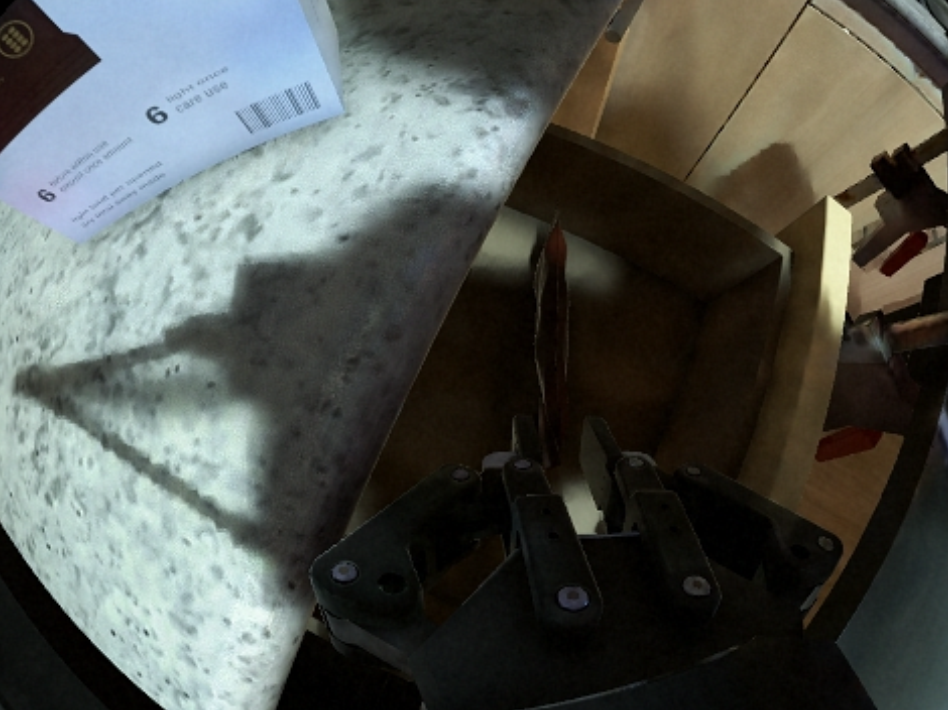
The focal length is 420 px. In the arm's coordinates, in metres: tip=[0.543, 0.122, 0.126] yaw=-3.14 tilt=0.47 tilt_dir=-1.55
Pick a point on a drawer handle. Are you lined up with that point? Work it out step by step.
Drawer handle: at (628, 7)
Going straight down, the gripper lands at: (545, 436)
Error right in the image ≈ 0.071 m
Error up in the image ≈ 0.302 m
Image right, in the arm's axes = (cos(yaw), sin(yaw)) = (cos(-3.14), sin(-3.14)) = (-1.000, -0.002)
Image up, in the arm's axes = (-sin(yaw), cos(yaw)) = (0.002, -1.000)
Move = error right × image right + error up × image up = 0.071 × (-1.000, -0.002) + 0.302 × (0.002, -1.000) = (-0.070, -0.302) m
Goal = tip + move = (0.543, 0.122) + (-0.070, -0.302) = (0.473, -0.180) m
Distance to move = √((-0.070)² + (-0.302)²) = 0.310 m
Lined up (within 0.02 m)? 0.310 ≥ 0.02, so no
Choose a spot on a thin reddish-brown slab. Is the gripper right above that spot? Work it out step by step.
Thin reddish-brown slab: at (547, 349)
Going straight down, the gripper lands at: (545, 436)
Error right in the image ≈ -0.001 m
Error up in the image ≈ 0.040 m
Image right, in the arm's axes = (cos(yaw), sin(yaw)) = (cos(-3.14), sin(-3.14)) = (-1.000, -0.002)
Image up, in the arm's axes = (-sin(yaw), cos(yaw)) = (0.002, -1.000)
Move = error right × image right + error up × image up = -0.001 × (-1.000, -0.002) + 0.040 × (0.002, -1.000) = (0.001, -0.040) m
Goal = tip + move = (0.543, 0.122) + (0.001, -0.040) = (0.544, 0.082) m
Distance to move = √(0.001² + (-0.040)²) = 0.040 m
Lined up (within 0.02 m)? 0.040 ≥ 0.02, so no
